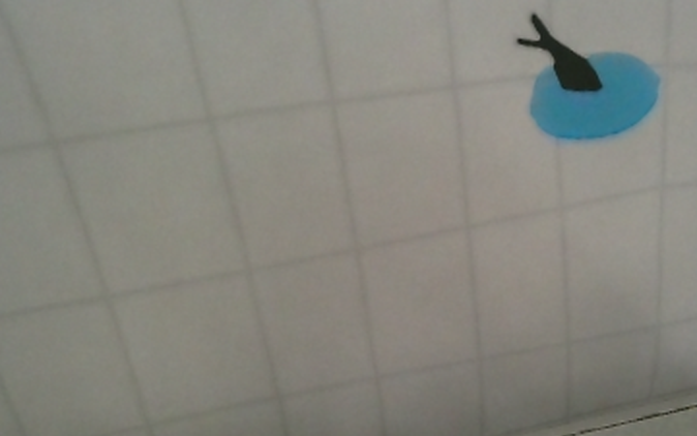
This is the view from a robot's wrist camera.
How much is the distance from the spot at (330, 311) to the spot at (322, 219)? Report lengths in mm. 59 mm.
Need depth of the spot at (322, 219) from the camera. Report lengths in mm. 369 mm.
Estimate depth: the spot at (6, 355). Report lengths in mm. 376 mm.
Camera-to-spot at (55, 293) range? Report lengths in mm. 368 mm.
